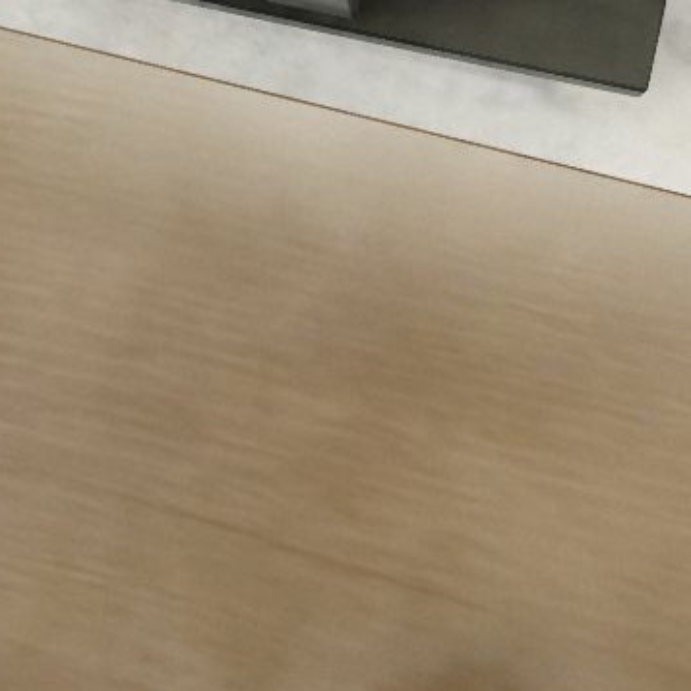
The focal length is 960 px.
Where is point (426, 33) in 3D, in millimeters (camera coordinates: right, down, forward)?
(68, -257, 777)

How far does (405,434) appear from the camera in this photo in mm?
169

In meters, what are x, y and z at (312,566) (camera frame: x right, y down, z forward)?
(-0.005, 0.039, 0.172)

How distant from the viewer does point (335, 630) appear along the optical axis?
173 millimetres

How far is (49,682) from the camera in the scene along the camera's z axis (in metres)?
0.179

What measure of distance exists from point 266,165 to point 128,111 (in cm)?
2.6

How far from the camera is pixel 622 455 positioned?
16.5 cm

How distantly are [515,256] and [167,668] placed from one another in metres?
0.096

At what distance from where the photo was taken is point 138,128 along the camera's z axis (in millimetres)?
170

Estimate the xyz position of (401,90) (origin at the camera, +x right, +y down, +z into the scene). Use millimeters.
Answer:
(52, -232, 859)

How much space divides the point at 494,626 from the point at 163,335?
7.8 cm

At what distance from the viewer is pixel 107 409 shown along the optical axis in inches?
6.86

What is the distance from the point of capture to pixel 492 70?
84.9 cm

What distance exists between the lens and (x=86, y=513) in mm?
176

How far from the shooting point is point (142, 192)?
0.561 ft
